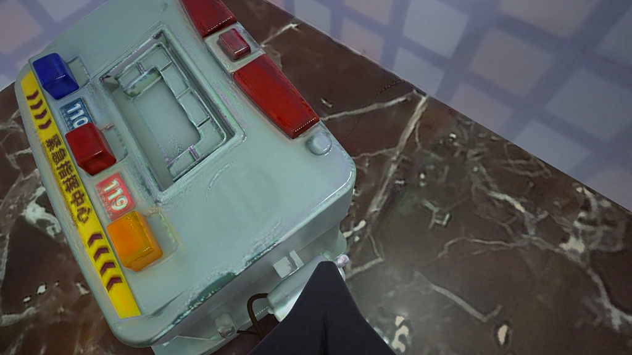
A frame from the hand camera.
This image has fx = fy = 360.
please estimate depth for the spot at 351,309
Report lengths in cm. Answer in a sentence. The camera sees the spot at 351,309 at a depth of 7.5 cm.
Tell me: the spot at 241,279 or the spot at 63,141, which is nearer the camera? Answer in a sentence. For the spot at 241,279 versus the spot at 63,141, closer to the camera is the spot at 241,279.
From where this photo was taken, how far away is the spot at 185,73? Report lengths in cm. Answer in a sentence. The distance from the camera to the spot at 185,73 is 23.8 cm.
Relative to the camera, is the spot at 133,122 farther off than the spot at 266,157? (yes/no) yes
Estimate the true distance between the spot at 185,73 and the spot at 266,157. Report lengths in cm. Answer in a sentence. The Euclidean distance from the spot at 185,73 to the spot at 266,157 measures 9.2 cm.
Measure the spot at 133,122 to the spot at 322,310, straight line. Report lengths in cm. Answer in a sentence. In the real scene, the spot at 133,122 and the spot at 322,310 are separated by 22.0 cm, point to point.
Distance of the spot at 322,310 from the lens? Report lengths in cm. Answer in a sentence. Relative to the camera, the spot at 322,310 sits at a depth of 7.4 cm.
